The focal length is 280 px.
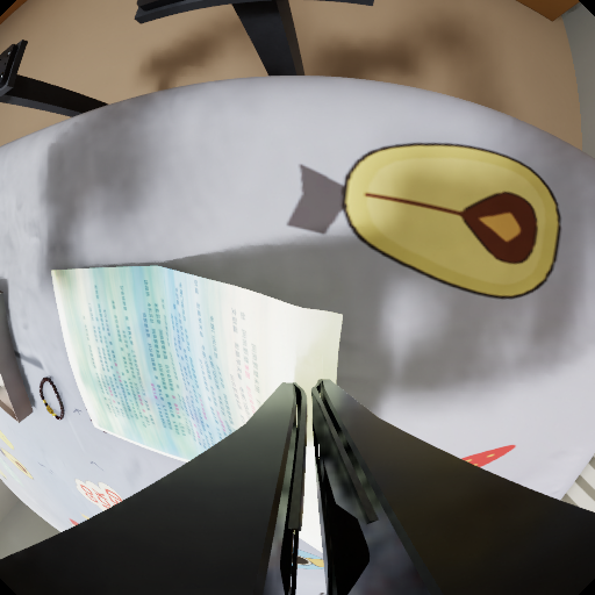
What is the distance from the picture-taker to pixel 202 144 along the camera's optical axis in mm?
150

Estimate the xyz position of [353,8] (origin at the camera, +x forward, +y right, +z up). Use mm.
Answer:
(478, 158, 808)

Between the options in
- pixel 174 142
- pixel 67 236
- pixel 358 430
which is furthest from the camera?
pixel 67 236

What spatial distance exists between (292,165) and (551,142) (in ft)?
0.588

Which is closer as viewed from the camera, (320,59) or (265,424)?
(265,424)

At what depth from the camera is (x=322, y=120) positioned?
0.135m

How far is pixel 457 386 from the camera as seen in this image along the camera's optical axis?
0.154 m

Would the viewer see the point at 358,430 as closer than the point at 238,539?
No

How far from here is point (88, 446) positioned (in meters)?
0.266

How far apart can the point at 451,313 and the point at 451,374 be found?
4.1 cm

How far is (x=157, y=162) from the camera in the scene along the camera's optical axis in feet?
0.518

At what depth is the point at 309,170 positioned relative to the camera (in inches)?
5.62

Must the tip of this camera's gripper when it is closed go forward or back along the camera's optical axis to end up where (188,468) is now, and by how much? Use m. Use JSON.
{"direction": "back", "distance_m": 0.051}

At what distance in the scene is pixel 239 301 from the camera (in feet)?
0.359

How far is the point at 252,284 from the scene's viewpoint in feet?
0.537

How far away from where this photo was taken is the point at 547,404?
0.471ft

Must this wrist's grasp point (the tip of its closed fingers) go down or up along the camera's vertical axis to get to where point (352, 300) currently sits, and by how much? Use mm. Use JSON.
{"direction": "up", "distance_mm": 30}

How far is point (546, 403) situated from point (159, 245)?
1.000 ft

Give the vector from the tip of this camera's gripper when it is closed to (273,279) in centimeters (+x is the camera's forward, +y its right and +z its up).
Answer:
(8.1, -1.7, 4.2)

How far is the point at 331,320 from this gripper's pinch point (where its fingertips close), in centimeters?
2.6

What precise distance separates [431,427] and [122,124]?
31.7cm

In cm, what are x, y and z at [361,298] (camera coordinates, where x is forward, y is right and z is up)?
(15.3, 3.6, 0.0)

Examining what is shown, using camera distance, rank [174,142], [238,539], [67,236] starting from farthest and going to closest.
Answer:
[67,236]
[174,142]
[238,539]

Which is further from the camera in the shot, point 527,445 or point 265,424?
point 527,445

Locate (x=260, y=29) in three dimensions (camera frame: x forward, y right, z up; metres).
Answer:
(0.200, -0.039, 0.282)

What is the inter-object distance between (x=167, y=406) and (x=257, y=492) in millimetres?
209

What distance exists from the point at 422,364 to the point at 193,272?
152mm
